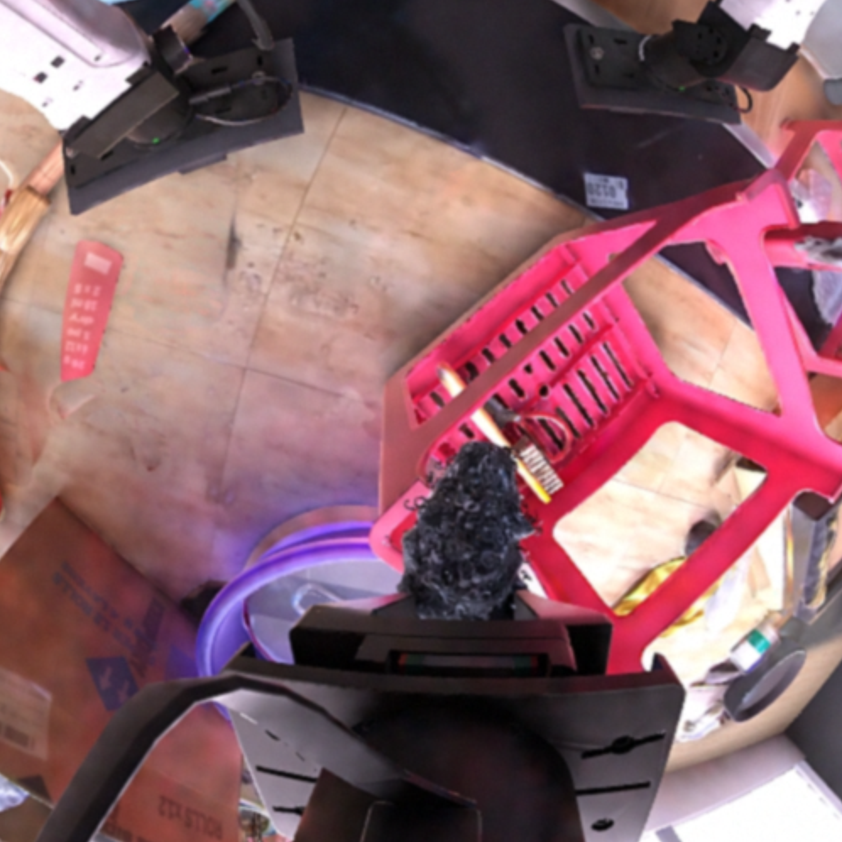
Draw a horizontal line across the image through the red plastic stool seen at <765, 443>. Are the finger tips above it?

no

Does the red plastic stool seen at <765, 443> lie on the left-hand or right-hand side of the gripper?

right

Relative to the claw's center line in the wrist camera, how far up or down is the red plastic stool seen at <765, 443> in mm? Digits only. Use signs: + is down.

-33

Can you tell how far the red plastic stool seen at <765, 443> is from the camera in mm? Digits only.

444

